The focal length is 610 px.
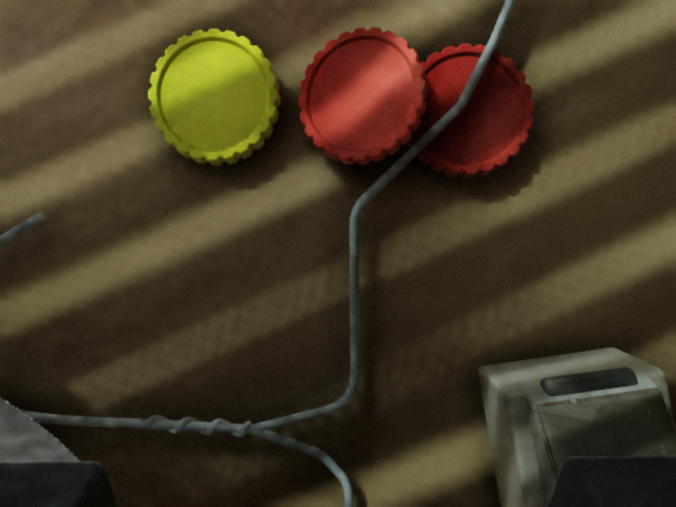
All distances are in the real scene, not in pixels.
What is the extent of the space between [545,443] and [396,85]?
3.47 inches

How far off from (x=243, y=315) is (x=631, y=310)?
3.99 inches

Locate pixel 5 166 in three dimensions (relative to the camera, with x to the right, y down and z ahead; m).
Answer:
(-0.087, -0.023, 0.160)

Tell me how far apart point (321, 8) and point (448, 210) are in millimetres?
63

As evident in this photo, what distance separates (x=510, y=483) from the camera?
0.470 feet

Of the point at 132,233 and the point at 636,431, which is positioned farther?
the point at 132,233

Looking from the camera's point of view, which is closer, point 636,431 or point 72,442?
point 636,431

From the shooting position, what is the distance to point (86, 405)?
15.9 centimetres

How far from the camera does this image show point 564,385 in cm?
13.2

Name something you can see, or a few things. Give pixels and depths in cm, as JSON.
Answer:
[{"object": "bent wire", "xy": [455, 111], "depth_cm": 15.2}, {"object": "red disc", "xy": [364, 113], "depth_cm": 15.1}, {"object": "yellow disc", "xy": [194, 94], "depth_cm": 15.5}]

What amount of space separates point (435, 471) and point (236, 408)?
54 mm

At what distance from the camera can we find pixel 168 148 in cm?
16.1

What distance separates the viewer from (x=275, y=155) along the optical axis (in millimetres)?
161

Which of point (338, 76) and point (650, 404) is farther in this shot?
point (338, 76)

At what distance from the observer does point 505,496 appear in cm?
15.0

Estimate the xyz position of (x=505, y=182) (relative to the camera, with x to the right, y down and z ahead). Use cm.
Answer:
(4.4, -1.9, 16.2)

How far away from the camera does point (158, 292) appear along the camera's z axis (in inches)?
6.29

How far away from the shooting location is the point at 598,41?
0.163 meters
